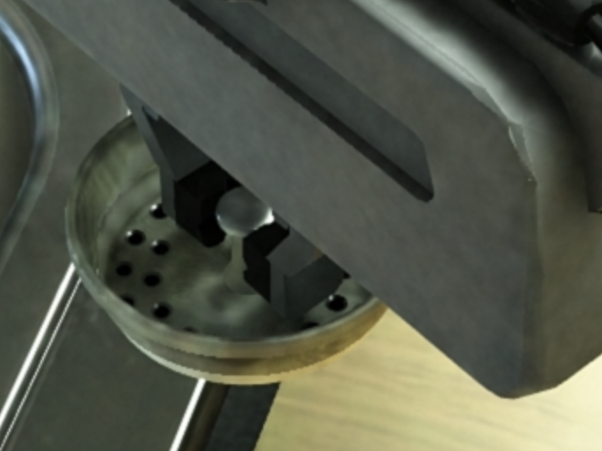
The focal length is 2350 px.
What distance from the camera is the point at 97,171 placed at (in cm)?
53.5

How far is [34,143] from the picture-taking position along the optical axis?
2.247 feet

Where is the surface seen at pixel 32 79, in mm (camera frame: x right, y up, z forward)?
(-80, 43, 701)

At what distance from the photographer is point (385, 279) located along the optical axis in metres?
0.455

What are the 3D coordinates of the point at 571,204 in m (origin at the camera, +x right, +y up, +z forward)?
(0.047, 0.004, 0.412)

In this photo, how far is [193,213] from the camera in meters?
0.528

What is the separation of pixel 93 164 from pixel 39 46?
0.182 metres

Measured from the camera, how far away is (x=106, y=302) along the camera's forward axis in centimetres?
50.6

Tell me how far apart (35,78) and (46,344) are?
4.05 inches

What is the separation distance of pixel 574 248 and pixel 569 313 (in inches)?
0.60

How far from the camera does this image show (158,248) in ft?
1.792

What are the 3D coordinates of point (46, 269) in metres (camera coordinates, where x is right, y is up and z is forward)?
(-0.070, -0.012, 0.647)

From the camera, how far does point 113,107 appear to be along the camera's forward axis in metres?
0.689

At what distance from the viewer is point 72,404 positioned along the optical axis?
0.619m

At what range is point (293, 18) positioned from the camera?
43.2 cm
